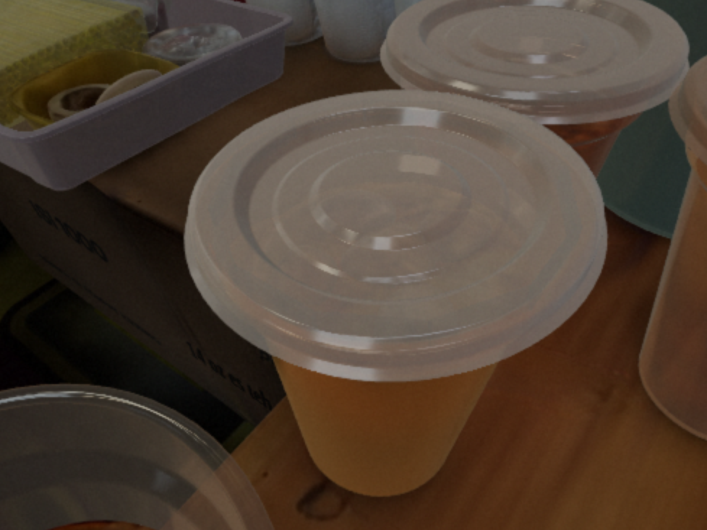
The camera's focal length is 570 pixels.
- Any idea how far the plastic tray at pixel <67, 166> is from point <153, 373>, in centimetres?
= 32.2
- Any idea how far point <55, 93> is from point <23, 351>, in centimetres?
= 35.4
- Any idea how far point <139, 367> is from point <206, 397>, in centimetres?
= 9.7
